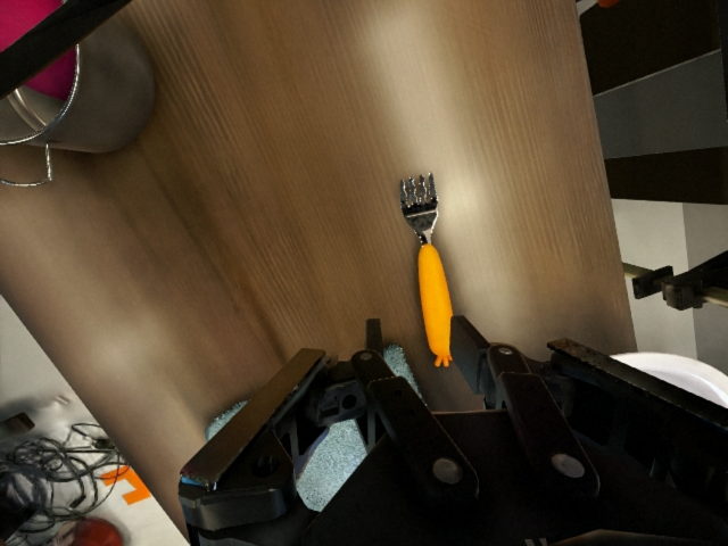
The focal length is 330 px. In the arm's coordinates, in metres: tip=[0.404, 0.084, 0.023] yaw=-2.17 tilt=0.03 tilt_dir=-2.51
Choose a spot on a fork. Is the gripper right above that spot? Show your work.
Fork: at (420, 217)
Going straight down, the gripper lands at: (391, 283)
Error right in the picture ≈ 0.020 m
Error up in the picture ≈ 0.050 m
Picture right, in the arm's axes = (cos(yaw), sin(yaw)) = (cos(-2.17), sin(-2.17)) = (-0.564, -0.826)
Picture up, in the arm's axes = (-sin(yaw), cos(yaw)) = (0.826, -0.564)
Move = error right · picture right + error up · picture up = 0.020 · (-0.564, -0.826) + 0.050 · (0.826, -0.564) = (0.030, -0.045) m
Target = tip + move = (0.404, 0.084) + (0.030, -0.045) = (0.434, 0.039) m
Length of the move = √(0.030² + (-0.045)²) = 0.054 m
Lined up (within 0.02 m)? 0.054 ≥ 0.02, so no
